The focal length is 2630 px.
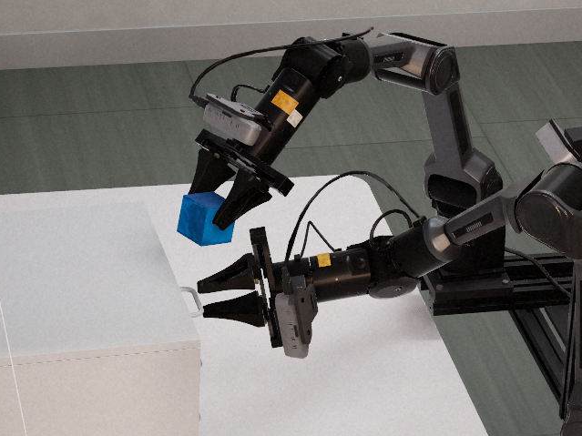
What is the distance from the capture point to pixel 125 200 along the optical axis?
3.969m

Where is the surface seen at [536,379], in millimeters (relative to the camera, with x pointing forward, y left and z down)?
(4934, -461, 303)

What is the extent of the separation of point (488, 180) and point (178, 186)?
2.079ft

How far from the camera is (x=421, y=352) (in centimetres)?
360.6

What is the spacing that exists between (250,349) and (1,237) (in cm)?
54.7

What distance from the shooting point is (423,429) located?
3434mm

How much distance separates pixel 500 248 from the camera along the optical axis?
3634mm

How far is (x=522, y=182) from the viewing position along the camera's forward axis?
3.018 meters

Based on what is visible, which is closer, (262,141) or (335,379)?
(262,141)

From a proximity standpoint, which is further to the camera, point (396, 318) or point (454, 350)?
point (454, 350)

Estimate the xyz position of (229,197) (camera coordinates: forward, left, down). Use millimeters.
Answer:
(3114, 72, -25)

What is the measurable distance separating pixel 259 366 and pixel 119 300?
556 millimetres

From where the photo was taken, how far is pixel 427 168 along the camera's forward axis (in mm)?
3586

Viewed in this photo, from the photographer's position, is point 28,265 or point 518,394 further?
point 518,394

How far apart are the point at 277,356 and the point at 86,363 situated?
0.672 m

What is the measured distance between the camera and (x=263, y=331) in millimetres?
3641

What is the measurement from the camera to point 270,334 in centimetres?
317.6
